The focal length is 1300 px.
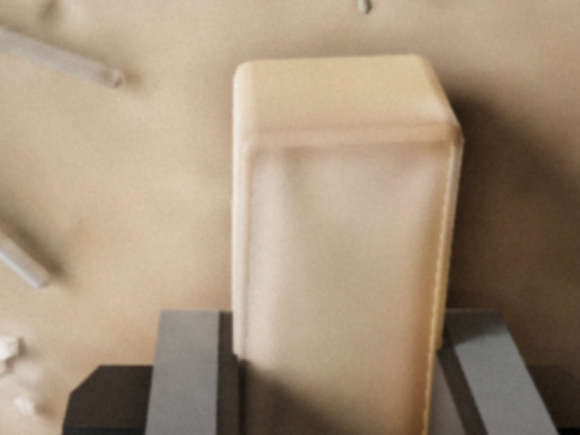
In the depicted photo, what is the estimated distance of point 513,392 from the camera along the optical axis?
0.322 ft

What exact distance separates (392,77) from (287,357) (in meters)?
0.025

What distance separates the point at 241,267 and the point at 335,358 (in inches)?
0.44

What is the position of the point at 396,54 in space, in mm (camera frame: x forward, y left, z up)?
(119, -10, 15)

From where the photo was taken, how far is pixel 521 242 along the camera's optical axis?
0.417 feet

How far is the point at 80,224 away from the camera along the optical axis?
12.4cm

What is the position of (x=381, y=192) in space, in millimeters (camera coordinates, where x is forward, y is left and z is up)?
(98, -7, 2)

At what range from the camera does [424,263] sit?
10.1 cm

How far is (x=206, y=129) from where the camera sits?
0.121 meters

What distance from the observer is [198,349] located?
10.3 cm

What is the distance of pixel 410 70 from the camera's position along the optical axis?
0.110 meters

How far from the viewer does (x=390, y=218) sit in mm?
99
